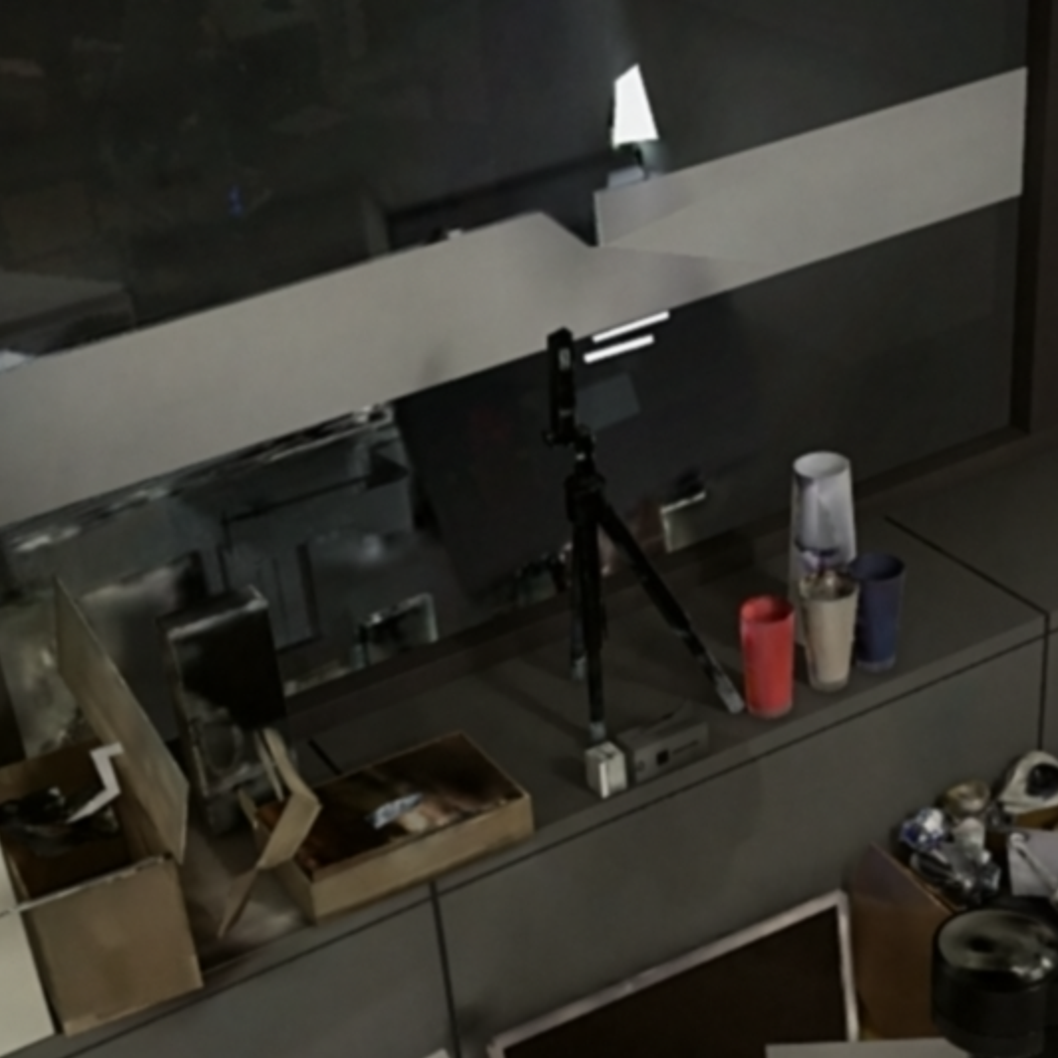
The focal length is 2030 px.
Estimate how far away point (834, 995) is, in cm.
318.4
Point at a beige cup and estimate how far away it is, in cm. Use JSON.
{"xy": [816, 591], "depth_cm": 297.1}
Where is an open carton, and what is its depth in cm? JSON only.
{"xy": [116, 963], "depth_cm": 252.3}
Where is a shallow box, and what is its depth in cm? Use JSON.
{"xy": [424, 788], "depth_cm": 277.3}
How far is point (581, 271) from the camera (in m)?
2.963
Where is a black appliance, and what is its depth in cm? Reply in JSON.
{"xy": [1015, 995], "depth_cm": 208.3}
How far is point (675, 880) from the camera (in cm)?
297.2
